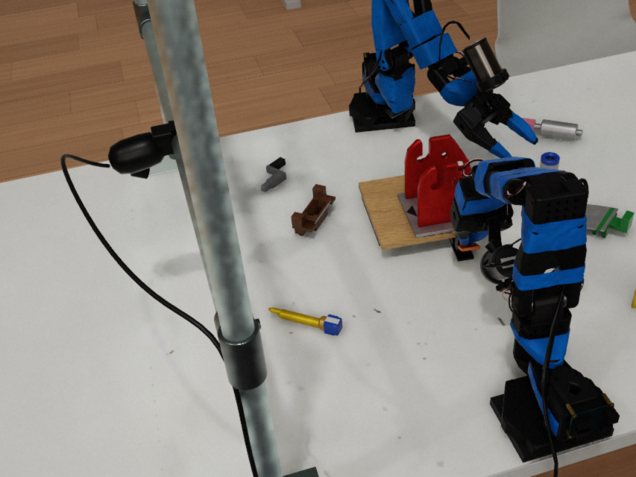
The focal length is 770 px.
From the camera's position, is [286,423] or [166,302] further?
[286,423]

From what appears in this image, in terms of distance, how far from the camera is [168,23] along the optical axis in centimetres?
40.6

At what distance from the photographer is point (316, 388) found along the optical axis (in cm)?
85.3

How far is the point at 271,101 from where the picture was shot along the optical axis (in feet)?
9.421

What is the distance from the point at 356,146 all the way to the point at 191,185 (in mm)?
774

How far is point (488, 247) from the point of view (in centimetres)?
82.3

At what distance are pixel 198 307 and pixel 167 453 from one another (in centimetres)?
21.6

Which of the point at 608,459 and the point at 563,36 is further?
the point at 563,36

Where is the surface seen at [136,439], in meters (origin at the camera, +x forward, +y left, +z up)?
(0.820, 0.194, -0.214)

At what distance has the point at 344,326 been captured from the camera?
0.924m

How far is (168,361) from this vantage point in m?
0.903

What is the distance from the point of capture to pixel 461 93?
1078 mm

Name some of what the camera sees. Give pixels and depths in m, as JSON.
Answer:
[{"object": "gold rod", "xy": [327, 325], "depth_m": 0.905}, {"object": "crank", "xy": [272, 167], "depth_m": 1.179}, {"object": "board", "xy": [385, 211], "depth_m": 1.043}, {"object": "flat grey plate", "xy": [604, 217], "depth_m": 1.017}, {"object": "roller", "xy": [572, 130], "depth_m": 1.178}]

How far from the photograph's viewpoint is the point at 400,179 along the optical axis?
1098mm

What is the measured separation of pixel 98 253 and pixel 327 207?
1.076 ft

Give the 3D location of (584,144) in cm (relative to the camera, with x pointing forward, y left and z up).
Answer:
(118.3, -41.5, 14.6)

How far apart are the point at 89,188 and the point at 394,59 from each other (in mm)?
510
